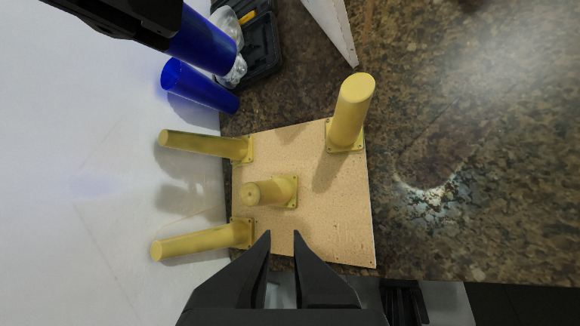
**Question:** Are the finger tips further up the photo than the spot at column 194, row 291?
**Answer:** yes

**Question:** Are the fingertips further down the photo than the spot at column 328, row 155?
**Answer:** yes

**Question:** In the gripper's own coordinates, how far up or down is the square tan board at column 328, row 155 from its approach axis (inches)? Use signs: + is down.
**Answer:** -0.2

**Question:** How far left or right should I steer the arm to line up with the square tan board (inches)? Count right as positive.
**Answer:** +2.9

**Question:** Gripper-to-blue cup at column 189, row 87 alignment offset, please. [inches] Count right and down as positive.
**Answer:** (-7.1, -4.7)

